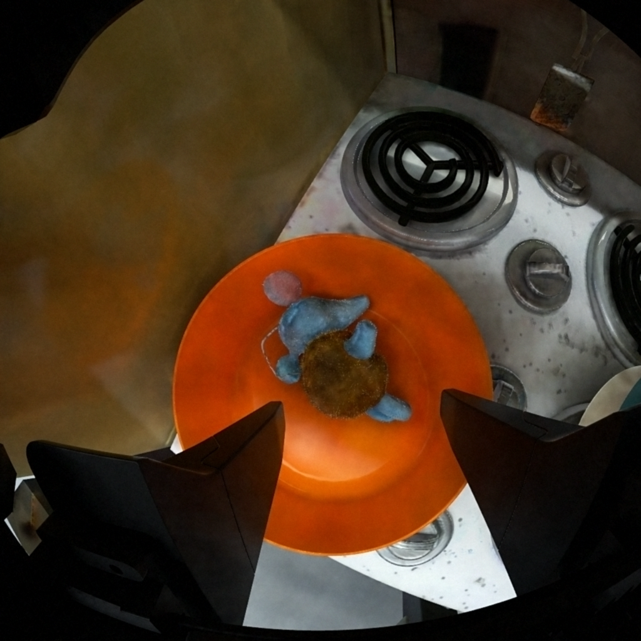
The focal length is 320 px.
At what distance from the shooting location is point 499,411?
0.242 feet

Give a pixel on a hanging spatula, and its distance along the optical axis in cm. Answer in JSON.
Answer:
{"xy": [571, 103], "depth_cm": 12.2}

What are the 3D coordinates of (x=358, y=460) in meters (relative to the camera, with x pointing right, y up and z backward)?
(0.022, -0.079, -0.170)

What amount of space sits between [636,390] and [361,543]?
0.16 meters

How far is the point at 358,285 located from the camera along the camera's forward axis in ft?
0.59

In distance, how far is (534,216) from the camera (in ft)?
0.62

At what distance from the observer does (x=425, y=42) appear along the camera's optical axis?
0.617 feet

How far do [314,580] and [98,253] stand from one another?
93.2 centimetres

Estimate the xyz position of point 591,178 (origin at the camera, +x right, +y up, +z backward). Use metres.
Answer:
(0.226, 0.118, -0.182)

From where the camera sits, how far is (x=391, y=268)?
0.514ft

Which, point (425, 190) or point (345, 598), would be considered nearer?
point (425, 190)

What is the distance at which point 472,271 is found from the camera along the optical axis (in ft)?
0.64

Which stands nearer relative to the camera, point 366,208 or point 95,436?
point 95,436

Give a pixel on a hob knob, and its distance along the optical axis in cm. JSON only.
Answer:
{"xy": [562, 166], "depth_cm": 17.9}

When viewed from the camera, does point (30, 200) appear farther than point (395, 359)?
No

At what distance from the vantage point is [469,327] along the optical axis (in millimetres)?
134

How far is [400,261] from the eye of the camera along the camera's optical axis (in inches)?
5.86

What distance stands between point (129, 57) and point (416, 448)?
0.22m

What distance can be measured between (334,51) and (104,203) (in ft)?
0.59
